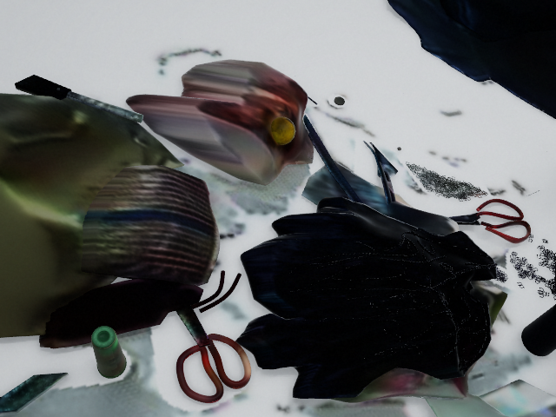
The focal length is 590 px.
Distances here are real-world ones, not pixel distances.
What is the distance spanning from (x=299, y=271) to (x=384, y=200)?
0.241 m

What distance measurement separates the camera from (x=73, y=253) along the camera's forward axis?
92.9cm

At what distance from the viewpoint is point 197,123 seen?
42.17 inches

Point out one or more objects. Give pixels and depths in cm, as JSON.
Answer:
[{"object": "dark teal flat parallelogram", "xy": [32, 384], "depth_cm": 84.0}]

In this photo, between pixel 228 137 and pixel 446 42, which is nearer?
pixel 228 137

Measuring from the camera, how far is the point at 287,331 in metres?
0.911

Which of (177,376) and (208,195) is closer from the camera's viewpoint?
(177,376)

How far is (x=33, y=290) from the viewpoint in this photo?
0.897m

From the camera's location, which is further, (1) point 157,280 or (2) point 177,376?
(1) point 157,280

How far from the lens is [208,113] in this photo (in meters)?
1.075

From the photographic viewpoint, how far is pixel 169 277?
939mm

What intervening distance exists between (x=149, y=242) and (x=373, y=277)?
36.1 cm

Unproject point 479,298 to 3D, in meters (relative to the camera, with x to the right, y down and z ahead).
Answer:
(0.336, 0.150, 0.988)

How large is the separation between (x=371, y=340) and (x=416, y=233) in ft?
0.738

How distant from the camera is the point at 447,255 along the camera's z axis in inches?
39.41

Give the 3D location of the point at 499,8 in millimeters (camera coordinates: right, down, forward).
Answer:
(529, -479, 1413)

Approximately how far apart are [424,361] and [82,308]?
0.520 metres

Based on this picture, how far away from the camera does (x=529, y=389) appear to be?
0.946m
